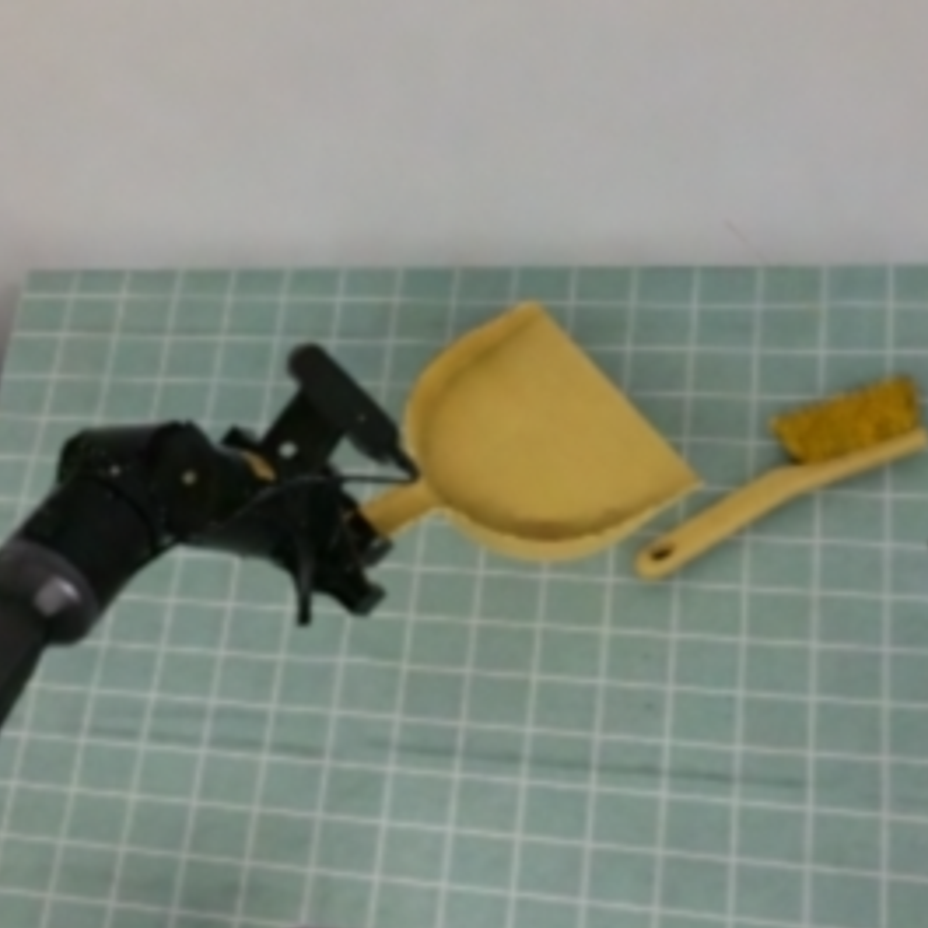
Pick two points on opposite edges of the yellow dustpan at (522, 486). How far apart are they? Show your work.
Physical size ~ 17.1 cm
Endpoints: (420, 375), (587, 556)
Apparent size = sqrt((587 - 420)**2 + (556 - 375)**2) = 246 px
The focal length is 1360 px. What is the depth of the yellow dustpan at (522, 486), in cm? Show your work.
Depth = focal length * physical size / apparent size = 1360 * 17.1 / 246 = 94.5 cm
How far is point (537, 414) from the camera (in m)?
0.94
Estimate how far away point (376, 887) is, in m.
0.94
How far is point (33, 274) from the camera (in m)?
1.18
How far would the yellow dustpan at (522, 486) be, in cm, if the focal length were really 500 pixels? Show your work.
Depth = focal length * physical size / apparent size = 500 * 17.1 / 246 = 34.8 cm
